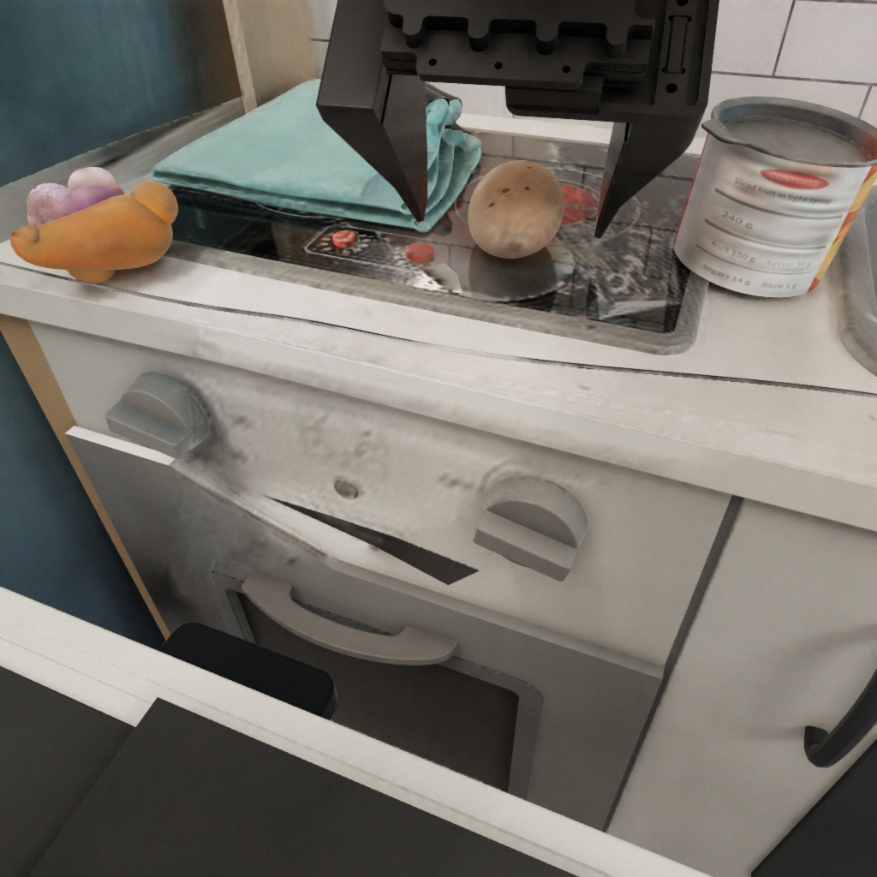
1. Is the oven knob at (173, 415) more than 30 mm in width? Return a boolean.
true
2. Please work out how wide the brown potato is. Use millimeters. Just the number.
40
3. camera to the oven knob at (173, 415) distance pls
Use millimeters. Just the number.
308
